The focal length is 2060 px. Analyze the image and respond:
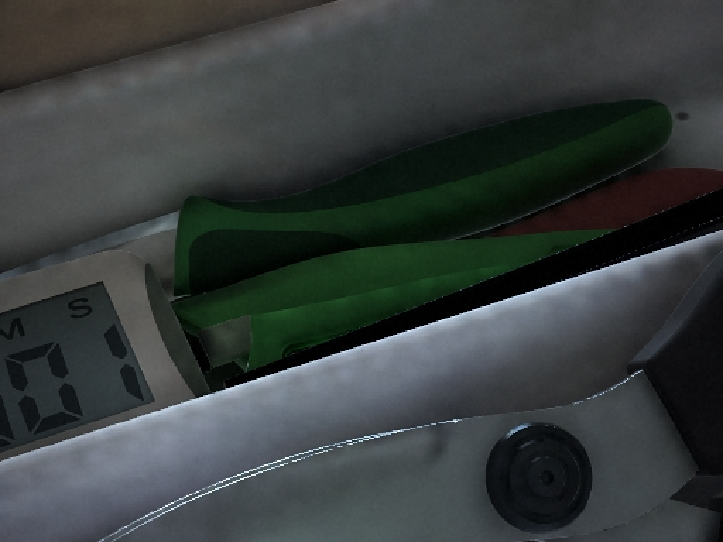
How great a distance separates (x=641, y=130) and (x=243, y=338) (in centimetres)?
10.4

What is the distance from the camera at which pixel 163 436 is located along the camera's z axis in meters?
0.363

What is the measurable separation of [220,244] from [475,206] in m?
0.055

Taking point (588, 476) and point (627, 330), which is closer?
point (588, 476)

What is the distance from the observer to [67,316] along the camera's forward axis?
1.361 feet

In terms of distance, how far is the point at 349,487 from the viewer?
351 millimetres

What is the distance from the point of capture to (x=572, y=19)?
1.528 feet

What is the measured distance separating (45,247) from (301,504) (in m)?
0.120

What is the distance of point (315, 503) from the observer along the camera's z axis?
34.9cm

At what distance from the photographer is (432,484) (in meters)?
0.355

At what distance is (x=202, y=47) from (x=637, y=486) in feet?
0.454

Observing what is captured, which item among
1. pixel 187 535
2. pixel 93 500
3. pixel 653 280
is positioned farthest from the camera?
pixel 653 280

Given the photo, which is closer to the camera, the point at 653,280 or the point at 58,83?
the point at 653,280

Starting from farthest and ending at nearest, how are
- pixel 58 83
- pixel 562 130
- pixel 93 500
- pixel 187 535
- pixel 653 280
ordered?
1. pixel 562 130
2. pixel 58 83
3. pixel 653 280
4. pixel 93 500
5. pixel 187 535

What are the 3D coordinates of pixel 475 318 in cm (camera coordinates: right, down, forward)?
(2.1, 0.9, 37.9)

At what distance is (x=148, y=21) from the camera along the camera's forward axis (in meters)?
0.432

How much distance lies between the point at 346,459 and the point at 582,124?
133 millimetres

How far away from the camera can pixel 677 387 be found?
0.365 metres

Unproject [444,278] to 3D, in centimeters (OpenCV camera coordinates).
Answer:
(1.7, 0.2, 42.5)

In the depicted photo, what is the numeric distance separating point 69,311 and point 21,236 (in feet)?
0.105

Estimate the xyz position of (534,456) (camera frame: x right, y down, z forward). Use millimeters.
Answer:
(30, 32, 357)

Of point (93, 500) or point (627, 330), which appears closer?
point (93, 500)

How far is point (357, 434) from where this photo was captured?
0.382 metres
